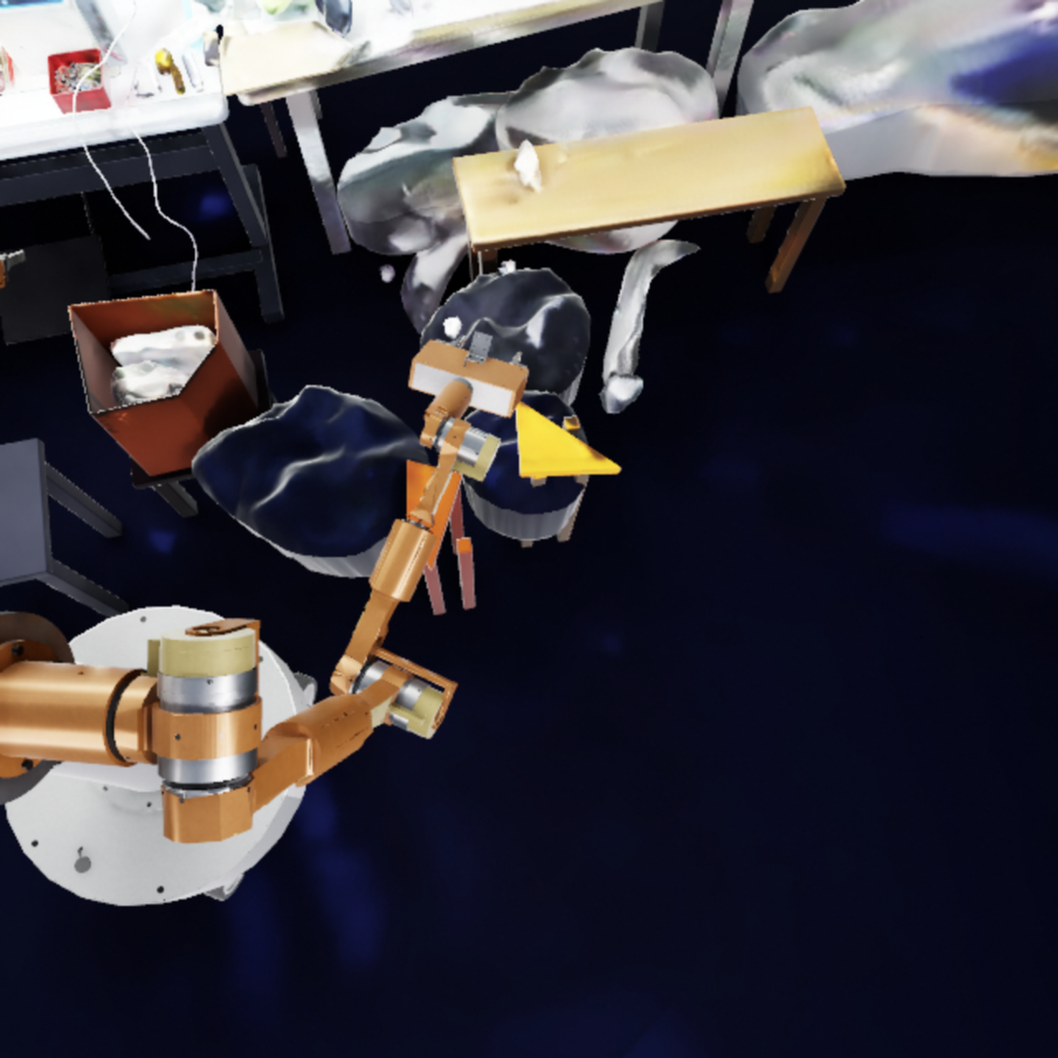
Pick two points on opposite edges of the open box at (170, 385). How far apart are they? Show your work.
Actual size ≈ 35.9 cm
Endpoints: (152, 295), (187, 467)
Apparent size = √((187 - 152)² + (467 - 295)²) = 176 px
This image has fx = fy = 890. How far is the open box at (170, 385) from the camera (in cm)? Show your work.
Distance from the camera = focal length · actual size / apparent size = 890 · 35.9 / 176 = 181.5 cm
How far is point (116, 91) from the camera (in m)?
1.65
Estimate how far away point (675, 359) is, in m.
2.33
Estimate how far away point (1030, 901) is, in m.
1.93
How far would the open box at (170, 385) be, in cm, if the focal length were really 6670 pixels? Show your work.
Distance from the camera = focal length · actual size / apparent size = 6670 · 35.9 / 176 = 1360.5 cm
